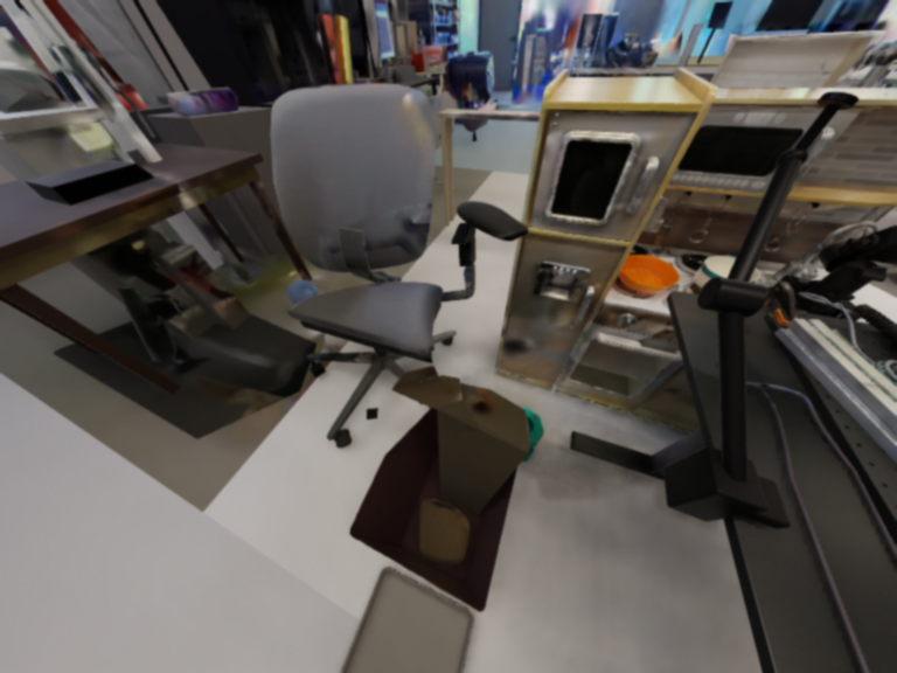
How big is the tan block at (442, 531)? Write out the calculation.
Real size ≈ 15.8 cm
Endpoints: (419, 531), (469, 531)
Size in the image = 469 - 419 = 50 px
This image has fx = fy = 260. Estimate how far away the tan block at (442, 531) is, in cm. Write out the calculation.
Depth = focal length · real size / size in the image = 260 · 15.8 / 50 = 82.2 cm
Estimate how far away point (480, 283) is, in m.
1.754
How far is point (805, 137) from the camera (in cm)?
27.0
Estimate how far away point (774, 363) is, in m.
0.455
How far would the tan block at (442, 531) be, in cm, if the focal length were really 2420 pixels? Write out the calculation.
Depth = focal length · real size / size in the image = 2420 · 15.8 / 50 = 764.7 cm
